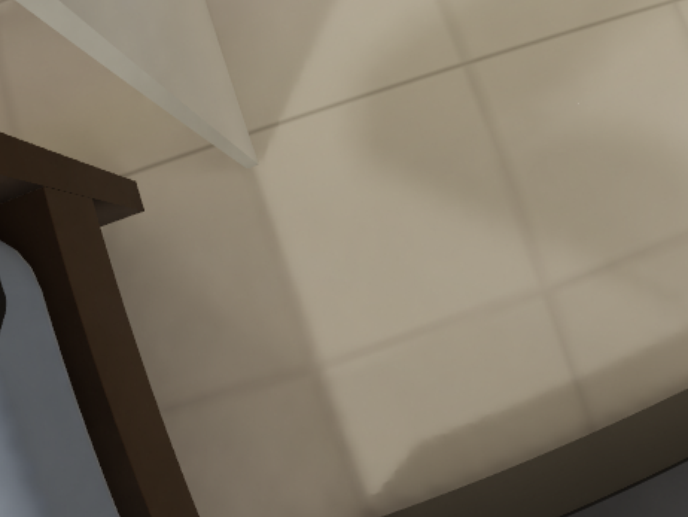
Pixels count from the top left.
**which one is more distant the spot at (186,105) or the spot at (60,181)
A. the spot at (186,105)
B. the spot at (60,181)**
B

**Distance of the spot at (29,310) from the lens?
A. 13 inches
B. 40 inches
C. 71 inches
D. 23 inches**
D

**Which is nearer in depth, the spot at (67,437) or the spot at (502,508)?
A. the spot at (67,437)
B. the spot at (502,508)**
A

**please estimate depth for the spot at (102,368)
A. 52 inches
B. 6 inches
C. 13 inches
D. 26 inches**
D

**depth of the spot at (104,367)
A. 26 inches
B. 14 inches
C. 49 inches**
A

